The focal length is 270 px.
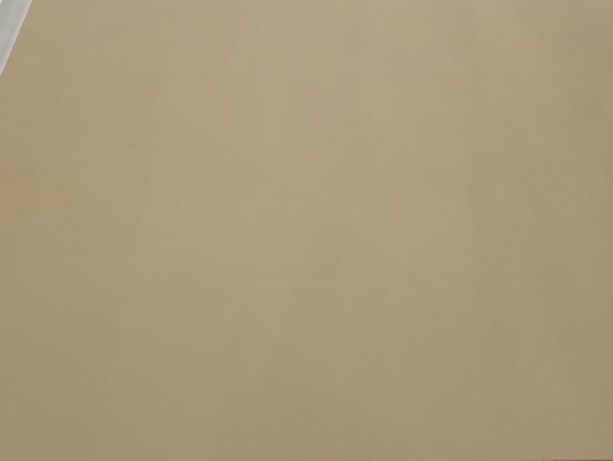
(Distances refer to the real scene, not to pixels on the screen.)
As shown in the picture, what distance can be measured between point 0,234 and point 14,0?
1.092 feet

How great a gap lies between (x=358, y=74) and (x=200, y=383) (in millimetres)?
140

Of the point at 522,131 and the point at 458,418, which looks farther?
the point at 522,131

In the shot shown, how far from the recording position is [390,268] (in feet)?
0.33

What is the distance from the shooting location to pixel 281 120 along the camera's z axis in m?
0.12

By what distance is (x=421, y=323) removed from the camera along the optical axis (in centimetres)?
9.6

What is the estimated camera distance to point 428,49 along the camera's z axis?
0.13 metres

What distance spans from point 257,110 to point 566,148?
13.1 cm

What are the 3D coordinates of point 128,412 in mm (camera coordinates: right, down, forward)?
(-59, 60, 88)

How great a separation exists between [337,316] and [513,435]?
6.6 centimetres

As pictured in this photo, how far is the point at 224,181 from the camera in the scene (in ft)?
0.36

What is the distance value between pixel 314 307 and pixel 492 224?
0.07 metres

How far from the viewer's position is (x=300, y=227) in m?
0.10

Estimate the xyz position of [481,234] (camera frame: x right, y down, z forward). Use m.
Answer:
(0.067, 0.002, 0.105)

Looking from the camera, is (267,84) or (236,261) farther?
(267,84)

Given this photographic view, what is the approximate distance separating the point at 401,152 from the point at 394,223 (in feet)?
0.10

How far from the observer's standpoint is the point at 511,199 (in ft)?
0.36

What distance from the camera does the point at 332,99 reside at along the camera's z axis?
120mm

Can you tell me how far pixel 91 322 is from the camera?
0.09 m

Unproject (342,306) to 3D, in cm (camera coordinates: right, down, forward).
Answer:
(1.3, 2.7, 9.7)
